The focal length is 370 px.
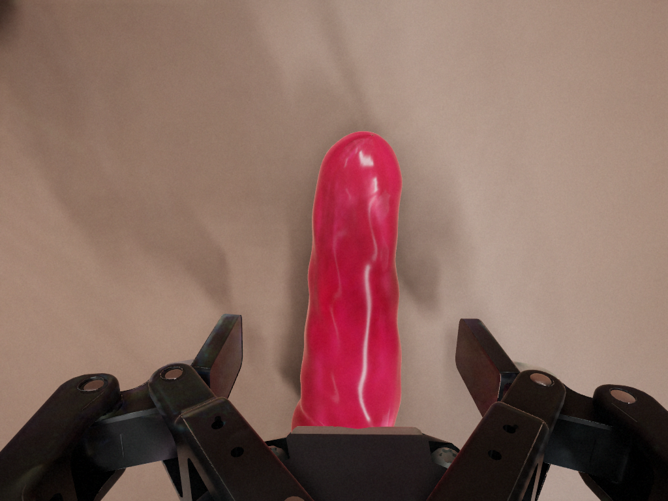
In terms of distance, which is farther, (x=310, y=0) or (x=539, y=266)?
(x=539, y=266)

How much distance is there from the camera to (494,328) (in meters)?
0.172

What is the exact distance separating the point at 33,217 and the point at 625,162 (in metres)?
0.247

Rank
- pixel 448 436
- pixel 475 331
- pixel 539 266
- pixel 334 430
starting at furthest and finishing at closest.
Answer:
pixel 448 436 > pixel 539 266 > pixel 475 331 > pixel 334 430

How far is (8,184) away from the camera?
0.153 m

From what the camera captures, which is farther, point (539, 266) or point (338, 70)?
point (539, 266)

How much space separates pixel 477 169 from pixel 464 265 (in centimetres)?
4.2

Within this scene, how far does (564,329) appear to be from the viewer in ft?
0.562

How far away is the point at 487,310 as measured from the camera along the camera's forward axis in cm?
16.9

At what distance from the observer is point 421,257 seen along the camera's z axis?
6.36 inches

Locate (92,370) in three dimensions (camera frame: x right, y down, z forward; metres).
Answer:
(-0.118, 0.058, 0.180)

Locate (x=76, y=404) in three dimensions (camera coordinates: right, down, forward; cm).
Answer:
(-6.1, 3.6, 8.7)

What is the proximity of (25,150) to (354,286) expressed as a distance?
144mm

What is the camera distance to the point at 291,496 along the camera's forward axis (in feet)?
0.204

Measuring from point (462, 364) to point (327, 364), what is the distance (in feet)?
0.170

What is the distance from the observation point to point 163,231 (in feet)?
0.521

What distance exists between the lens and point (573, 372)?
178mm
